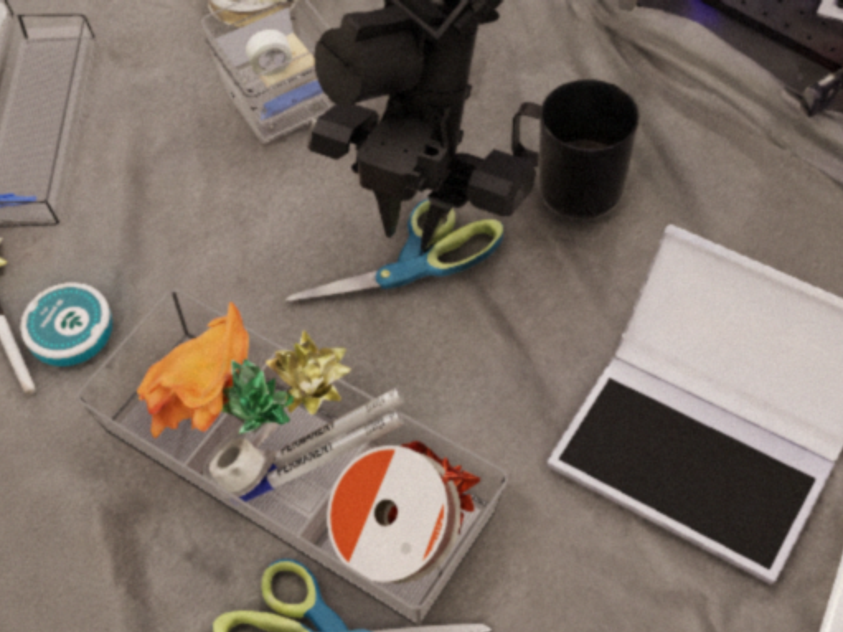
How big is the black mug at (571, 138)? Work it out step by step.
Real span ≈ 11.9 cm
Opposite edges: (557, 212), (584, 79)
Apparent span = sqrt((584 - 557)^2 + (212 - 79)^2) = 136 px
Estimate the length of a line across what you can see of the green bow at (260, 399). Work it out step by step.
Real span ≈ 5.3 cm
Opposite edges: (222, 391), (288, 405)
Apparent span = sqrt((288 - 222)^2 + (405 - 391)^2) = 67 px
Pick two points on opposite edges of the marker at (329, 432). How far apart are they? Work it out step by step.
Real span ≈ 11.8 cm
Opposite edges: (274, 461), (402, 394)
Apparent span = sqrt((402 - 274)^2 + (461 - 394)^2) = 144 px
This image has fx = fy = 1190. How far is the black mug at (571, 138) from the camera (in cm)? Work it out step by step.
Distance from the camera = focal length * real span / apparent span = 1190 * 11.9 / 136 = 104.1 cm
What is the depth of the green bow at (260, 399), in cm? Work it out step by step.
Distance from the camera = focal length * real span / apparent span = 1190 * 5.3 / 67 = 94.1 cm
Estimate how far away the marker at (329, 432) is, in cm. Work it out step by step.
Distance from the camera = focal length * real span / apparent span = 1190 * 11.8 / 144 = 97.5 cm
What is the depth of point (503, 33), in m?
1.224
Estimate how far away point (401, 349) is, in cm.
102.6
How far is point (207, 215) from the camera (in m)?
1.122
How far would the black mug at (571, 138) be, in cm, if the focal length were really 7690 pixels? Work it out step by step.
Distance from the camera = focal length * real span / apparent span = 7690 * 11.9 / 136 = 672.9 cm
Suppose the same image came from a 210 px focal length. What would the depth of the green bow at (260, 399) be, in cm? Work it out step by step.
Distance from the camera = focal length * real span / apparent span = 210 * 5.3 / 67 = 16.6 cm
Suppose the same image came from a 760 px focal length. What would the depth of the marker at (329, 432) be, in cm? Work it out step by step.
Distance from the camera = focal length * real span / apparent span = 760 * 11.8 / 144 = 62.3 cm
